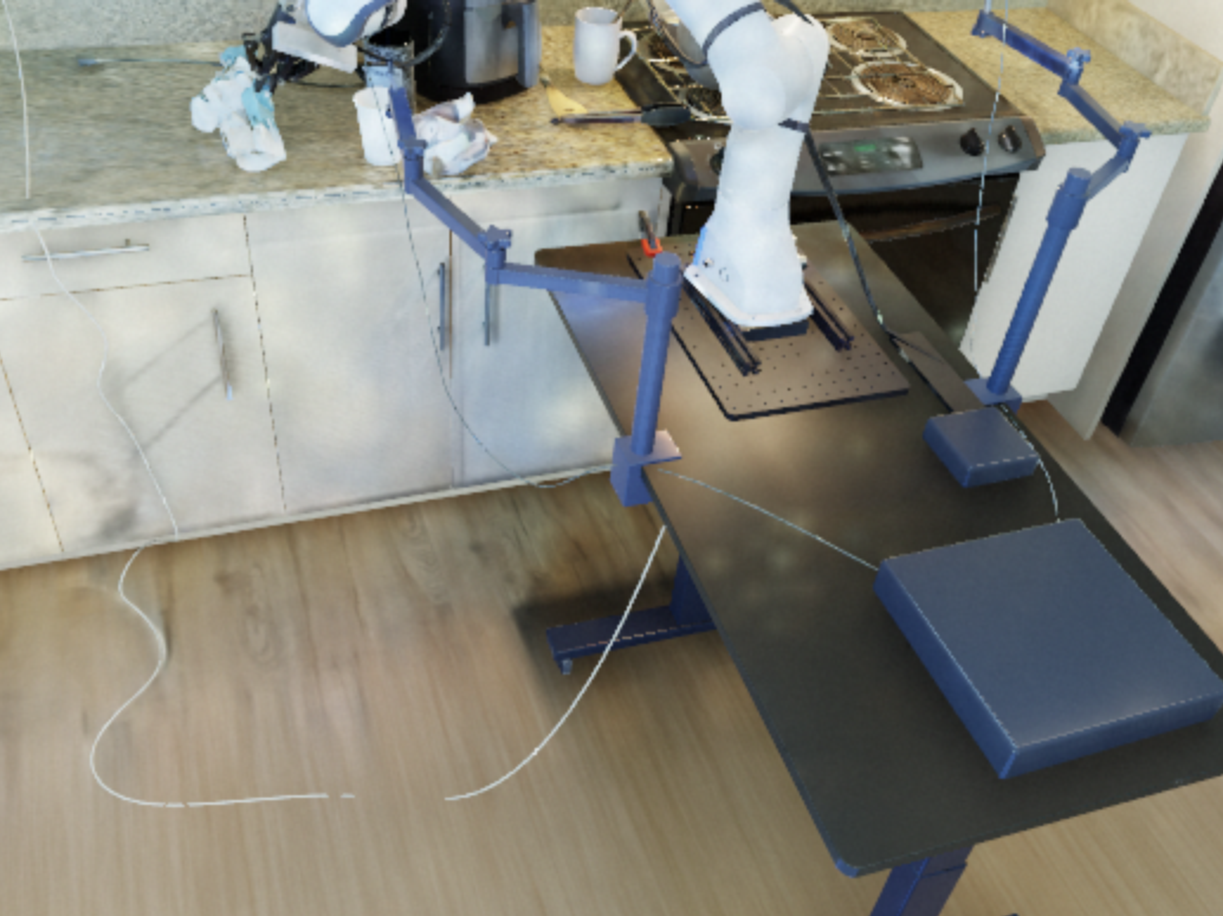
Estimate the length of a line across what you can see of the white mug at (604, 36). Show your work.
Actual span ≈ 14.3 cm
Opposite edges: (604, 9), (604, 82)
Apparent span = 82 − 9 = 73 px
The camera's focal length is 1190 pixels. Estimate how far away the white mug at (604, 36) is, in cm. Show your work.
Distance from the camera = focal length × actual span / apparent span = 1190 × 14.3 / 73 = 233.1 cm
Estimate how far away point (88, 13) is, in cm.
225.5
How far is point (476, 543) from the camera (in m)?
2.641
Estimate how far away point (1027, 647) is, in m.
1.384
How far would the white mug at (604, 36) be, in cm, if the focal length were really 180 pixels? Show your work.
Distance from the camera = focal length × actual span / apparent span = 180 × 14.3 / 73 = 35.3 cm
